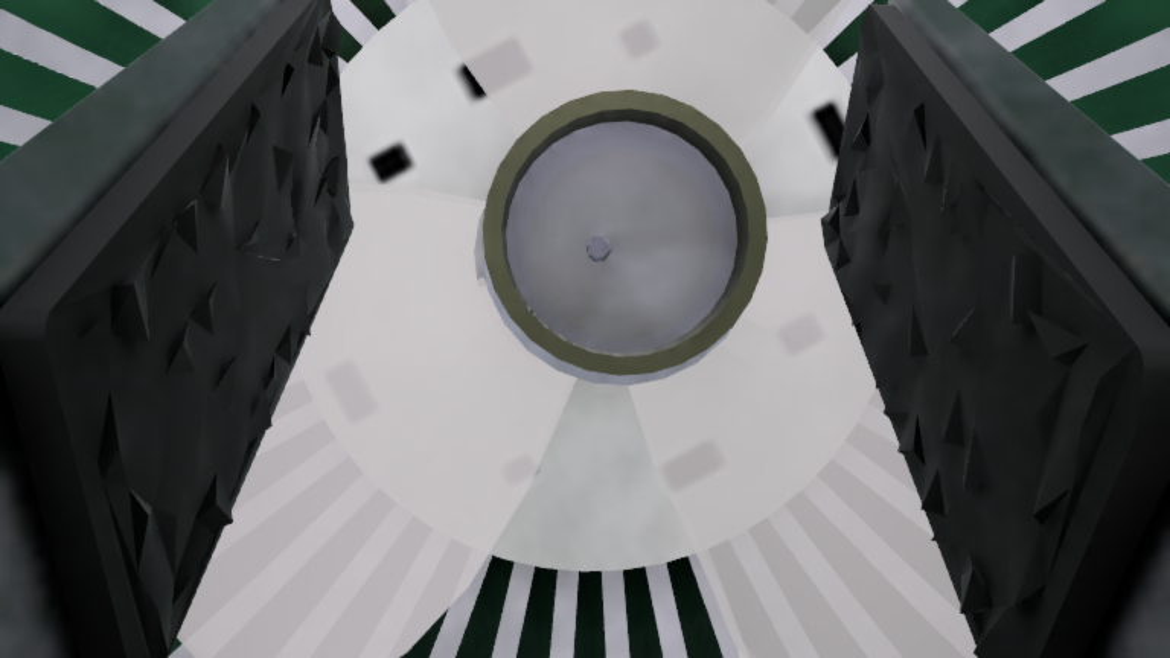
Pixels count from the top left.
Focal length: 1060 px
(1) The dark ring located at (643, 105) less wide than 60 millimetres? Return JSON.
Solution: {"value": true}
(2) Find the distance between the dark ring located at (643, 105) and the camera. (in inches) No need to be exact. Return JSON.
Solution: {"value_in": 4}
